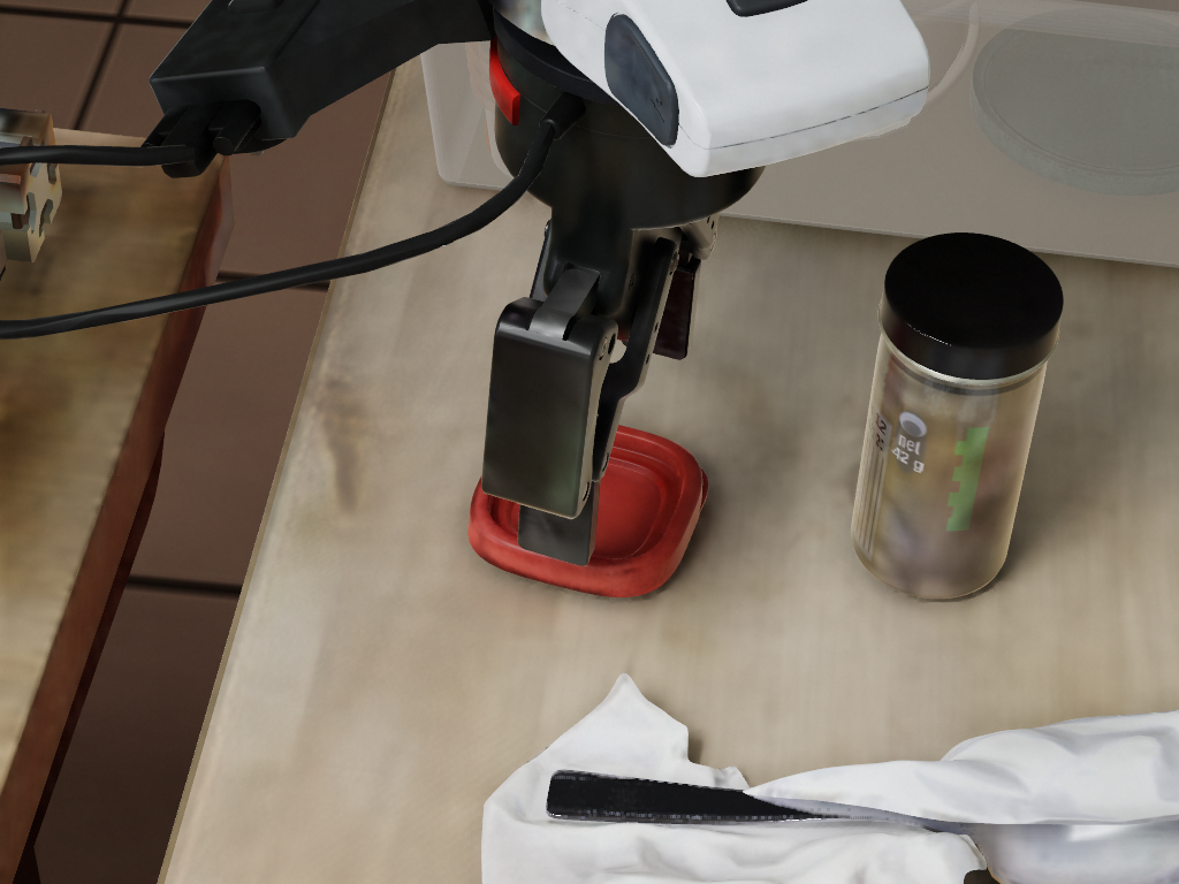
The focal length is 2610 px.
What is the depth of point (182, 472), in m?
2.064
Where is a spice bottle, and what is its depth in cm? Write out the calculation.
Position in the image: (973, 442)
Opposite edges: (863, 443), (1024, 470)
Size in pixels = √((1024 − 863)² + (470 − 443)²) = 163 px
Physical size ≈ 4.7 cm
Depth = focal length × physical size ÷ size in pixels = 2610 × 4.7 ÷ 163 = 75.3 cm
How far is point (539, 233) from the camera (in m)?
0.894
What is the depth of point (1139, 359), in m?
0.858
